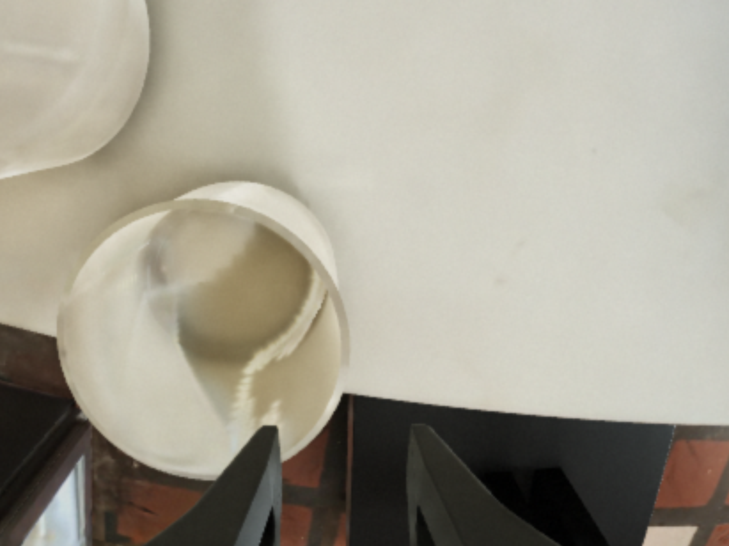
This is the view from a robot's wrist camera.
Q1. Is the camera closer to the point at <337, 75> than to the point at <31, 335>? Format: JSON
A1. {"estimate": true}

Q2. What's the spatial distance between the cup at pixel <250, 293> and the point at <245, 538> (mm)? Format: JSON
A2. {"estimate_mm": 118}

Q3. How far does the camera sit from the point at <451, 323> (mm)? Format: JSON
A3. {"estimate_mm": 194}

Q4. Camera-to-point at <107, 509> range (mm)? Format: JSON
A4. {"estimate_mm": 1312}

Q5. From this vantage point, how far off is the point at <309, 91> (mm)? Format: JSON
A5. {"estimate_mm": 174}

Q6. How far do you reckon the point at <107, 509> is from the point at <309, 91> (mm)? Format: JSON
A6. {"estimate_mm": 1426}

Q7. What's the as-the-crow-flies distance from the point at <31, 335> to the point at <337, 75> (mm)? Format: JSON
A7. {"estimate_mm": 1261}

